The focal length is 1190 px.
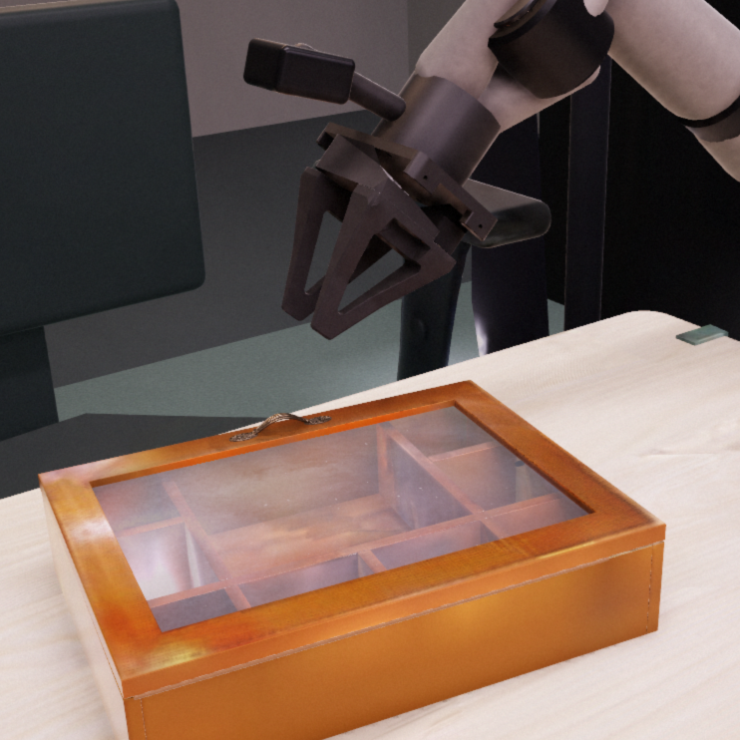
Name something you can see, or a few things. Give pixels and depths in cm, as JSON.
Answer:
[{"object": "brown wooden compartment box", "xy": [366, 533], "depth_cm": 56.6}]

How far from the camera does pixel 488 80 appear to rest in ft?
2.058

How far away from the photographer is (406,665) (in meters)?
0.521

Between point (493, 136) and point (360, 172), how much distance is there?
3.02 inches

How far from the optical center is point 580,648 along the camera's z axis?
56.2 cm

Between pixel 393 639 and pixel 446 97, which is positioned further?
pixel 446 97

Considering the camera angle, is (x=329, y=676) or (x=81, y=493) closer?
(x=329, y=676)

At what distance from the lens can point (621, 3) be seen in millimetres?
654

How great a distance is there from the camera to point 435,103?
0.617 m

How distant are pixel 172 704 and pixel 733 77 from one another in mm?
484

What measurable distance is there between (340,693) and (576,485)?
6.44 inches

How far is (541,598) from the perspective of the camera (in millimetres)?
540

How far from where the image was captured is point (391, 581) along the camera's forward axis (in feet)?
1.702

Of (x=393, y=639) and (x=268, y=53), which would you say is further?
(x=268, y=53)

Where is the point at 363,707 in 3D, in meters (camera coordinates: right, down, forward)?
(-0.003, 0.148, 0.519)

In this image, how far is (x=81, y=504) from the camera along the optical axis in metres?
0.593

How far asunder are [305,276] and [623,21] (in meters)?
0.227

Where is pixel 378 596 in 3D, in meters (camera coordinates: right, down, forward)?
(0.004, 0.097, 0.508)
